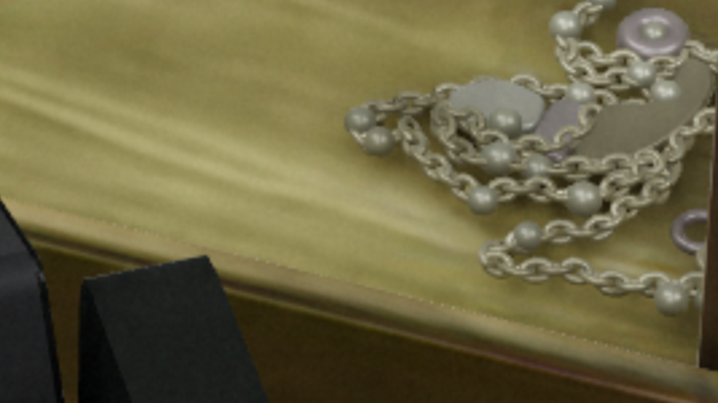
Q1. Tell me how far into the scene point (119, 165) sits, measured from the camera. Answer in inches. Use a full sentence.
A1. The z-distance from the camera to point (119, 165) is 33.6 in.

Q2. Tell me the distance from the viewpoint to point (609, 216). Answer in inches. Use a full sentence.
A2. Looking through the camera, point (609, 216) is about 33.3 in away.

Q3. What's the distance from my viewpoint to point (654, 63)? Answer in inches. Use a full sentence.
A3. The z-distance from the camera to point (654, 63) is 34.1 in.

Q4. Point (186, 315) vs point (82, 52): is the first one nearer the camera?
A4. Yep.

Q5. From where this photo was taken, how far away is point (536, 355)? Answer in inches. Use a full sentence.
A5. The camera depth at point (536, 355) is 30.7 in.

